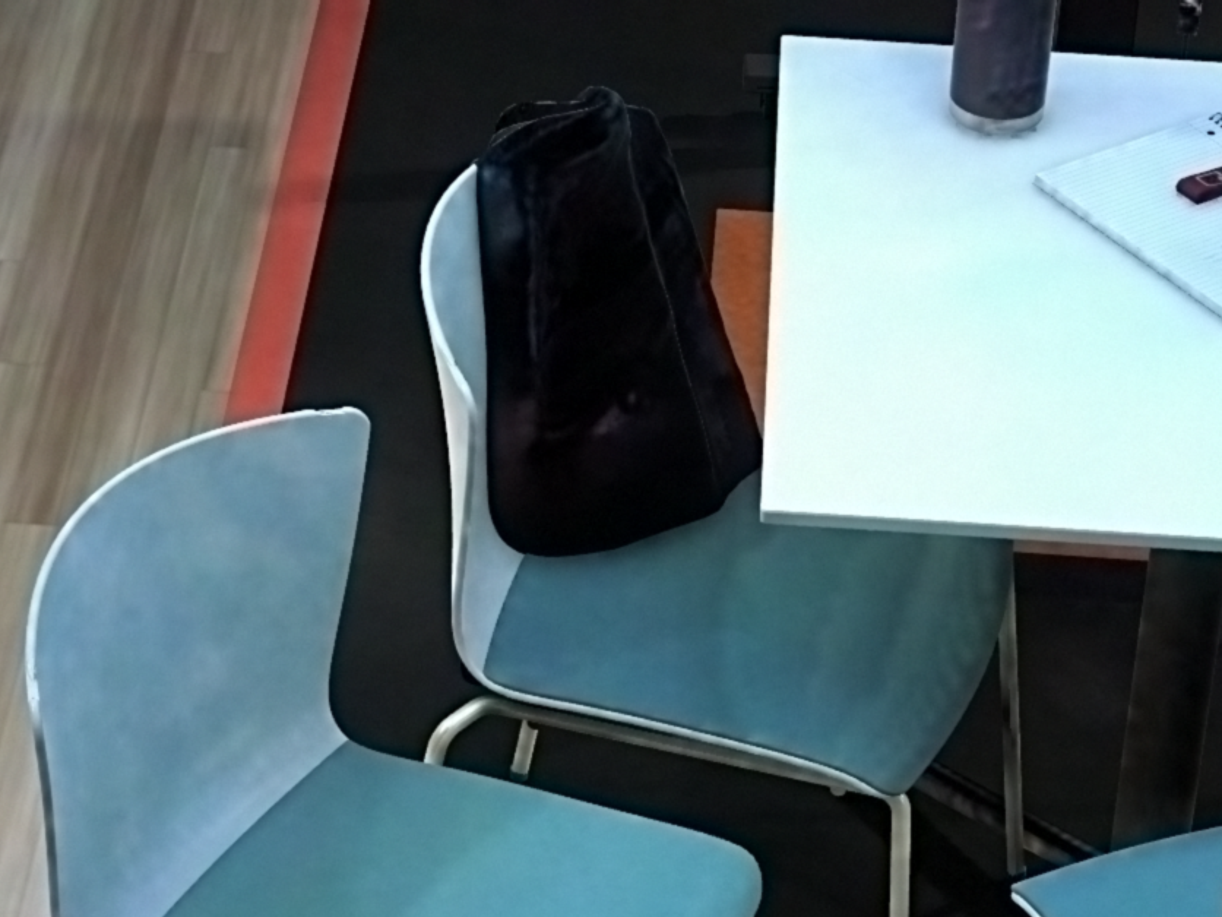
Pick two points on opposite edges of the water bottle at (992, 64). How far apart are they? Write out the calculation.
Physical size ~ 8.6 cm
Endpoints: (951, 61), (1049, 70)
Apparent size = sqrt((1049 - 951)**2 + (70 - 61)**2) = 98 px
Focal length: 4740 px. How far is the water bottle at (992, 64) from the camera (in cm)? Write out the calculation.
Distance from the camera = focal length * physical size / apparent size = 4740 * 8.6 / 98 = 416.0 cm
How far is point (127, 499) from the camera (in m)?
3.618
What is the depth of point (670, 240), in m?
4.145
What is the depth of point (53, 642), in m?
3.519
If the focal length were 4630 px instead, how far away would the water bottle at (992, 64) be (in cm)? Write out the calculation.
Distance from the camera = focal length * physical size / apparent size = 4630 * 8.6 / 98 = 406.3 cm
